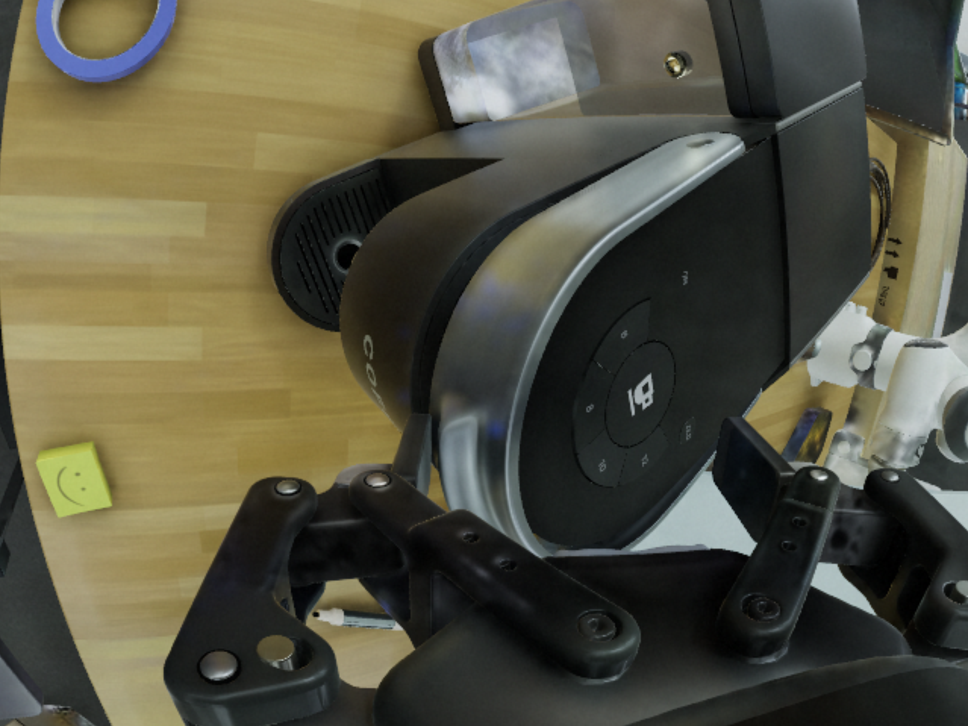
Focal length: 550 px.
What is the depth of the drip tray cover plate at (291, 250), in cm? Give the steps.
Actual size ≈ 10.5 cm
Edge pixels: (298, 305), (359, 174)
Size in pixels = sqrt((359 - 298)^2 + (305 - 174)^2) = 145 px
Distance from the camera = focal length * actual size / size in pixels = 550 * 10.5 / 145 = 39.8 cm
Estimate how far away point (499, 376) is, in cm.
13.1
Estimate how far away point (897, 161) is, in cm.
106.4
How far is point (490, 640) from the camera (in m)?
0.068
